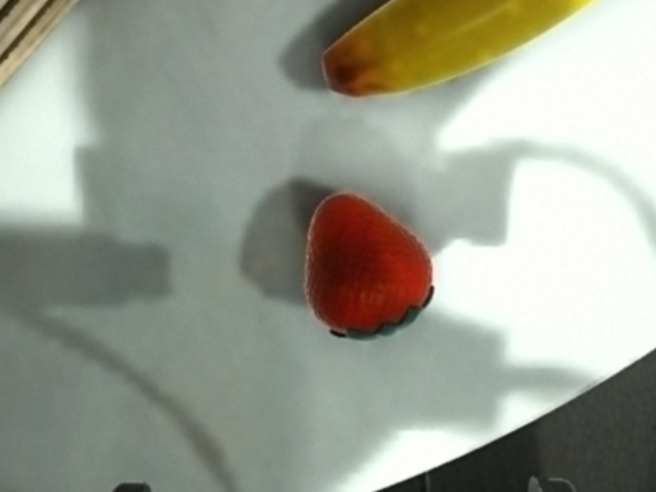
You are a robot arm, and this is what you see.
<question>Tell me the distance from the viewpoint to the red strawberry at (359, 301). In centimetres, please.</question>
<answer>Roughly 18.1 centimeters</answer>
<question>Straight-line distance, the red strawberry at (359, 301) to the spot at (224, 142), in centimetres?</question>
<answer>Roughly 7.7 centimeters</answer>
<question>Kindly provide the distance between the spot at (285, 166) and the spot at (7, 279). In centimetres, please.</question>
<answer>Roughly 11.8 centimeters</answer>
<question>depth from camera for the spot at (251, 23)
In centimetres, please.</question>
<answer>Roughly 19.2 centimeters</answer>
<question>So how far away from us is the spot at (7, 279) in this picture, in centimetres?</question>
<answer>Roughly 23.0 centimeters</answer>
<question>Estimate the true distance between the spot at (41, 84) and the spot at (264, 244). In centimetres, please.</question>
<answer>Roughly 9.7 centimeters</answer>
